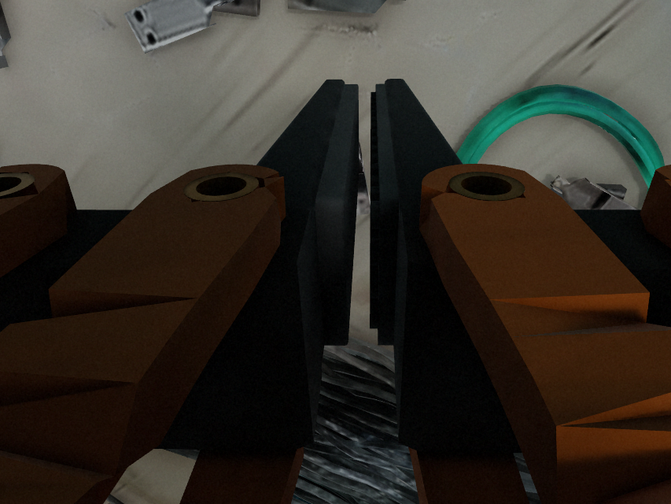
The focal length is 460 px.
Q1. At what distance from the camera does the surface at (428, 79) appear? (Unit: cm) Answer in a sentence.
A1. I'd estimate 15.2 cm.

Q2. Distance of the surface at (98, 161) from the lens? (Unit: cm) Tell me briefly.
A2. Somewhere near 17.5 cm.

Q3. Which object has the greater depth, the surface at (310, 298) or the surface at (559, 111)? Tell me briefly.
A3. the surface at (559, 111)

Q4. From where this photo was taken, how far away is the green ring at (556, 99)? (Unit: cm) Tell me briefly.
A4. 14.5 cm from the camera.

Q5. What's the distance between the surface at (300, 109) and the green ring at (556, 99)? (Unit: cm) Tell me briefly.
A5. Close to 8.5 cm.

